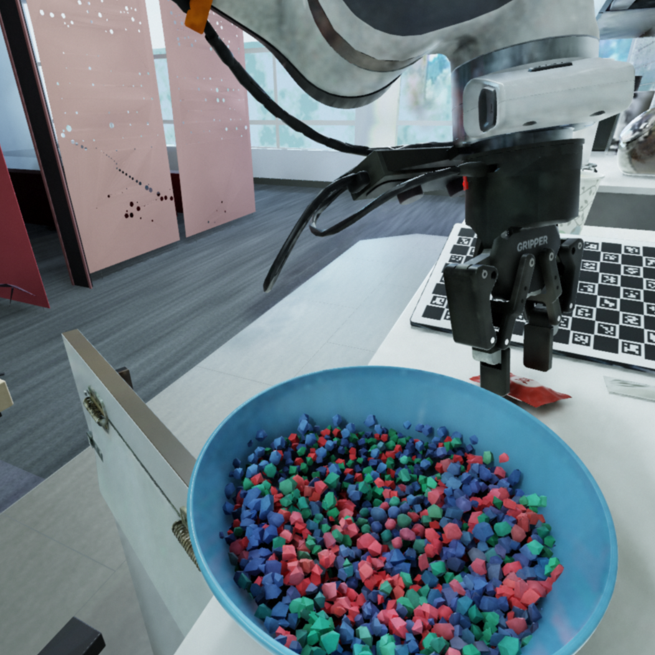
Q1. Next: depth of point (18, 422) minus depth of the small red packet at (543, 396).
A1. By about 134 centimeters.

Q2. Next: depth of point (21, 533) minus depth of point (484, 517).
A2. By about 103 centimeters.

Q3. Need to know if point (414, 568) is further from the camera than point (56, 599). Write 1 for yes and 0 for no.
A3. 0

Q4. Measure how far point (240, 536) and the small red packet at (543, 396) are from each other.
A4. ~25 centimeters

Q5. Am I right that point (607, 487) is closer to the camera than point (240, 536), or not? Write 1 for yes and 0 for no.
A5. 0

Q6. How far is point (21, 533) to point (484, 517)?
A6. roughly 148 centimeters

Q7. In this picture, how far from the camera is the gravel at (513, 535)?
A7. Depth: 20 centimeters.

